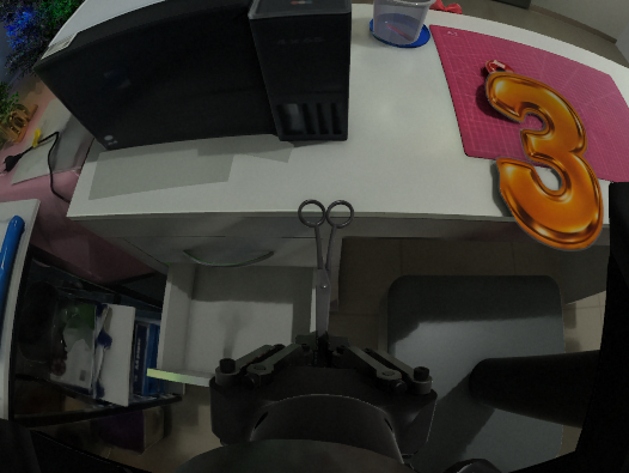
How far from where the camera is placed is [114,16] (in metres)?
0.24

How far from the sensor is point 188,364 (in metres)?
0.62

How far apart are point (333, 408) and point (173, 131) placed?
1.277ft

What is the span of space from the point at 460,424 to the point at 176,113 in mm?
892

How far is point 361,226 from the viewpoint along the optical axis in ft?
1.26

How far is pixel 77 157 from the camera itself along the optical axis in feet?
1.36

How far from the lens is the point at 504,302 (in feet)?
2.54

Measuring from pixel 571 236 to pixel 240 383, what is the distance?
40.0 cm

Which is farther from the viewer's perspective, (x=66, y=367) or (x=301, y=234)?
(x=66, y=367)

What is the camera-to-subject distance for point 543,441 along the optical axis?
2.015 ft

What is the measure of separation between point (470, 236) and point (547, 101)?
0.26 m

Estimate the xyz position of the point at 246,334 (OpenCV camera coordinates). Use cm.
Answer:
(-14.1, 20.3, 63.5)

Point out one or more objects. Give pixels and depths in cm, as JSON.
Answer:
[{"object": "metal scissors", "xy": [323, 268], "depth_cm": 25.8}, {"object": "black printer", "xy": [227, 84], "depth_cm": 30.3}]

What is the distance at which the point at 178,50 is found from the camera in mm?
255

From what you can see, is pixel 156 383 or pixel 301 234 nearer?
pixel 301 234

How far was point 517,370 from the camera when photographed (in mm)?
508

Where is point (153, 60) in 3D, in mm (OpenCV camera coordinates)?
(-161, -178, 262)

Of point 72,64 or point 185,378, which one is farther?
point 185,378
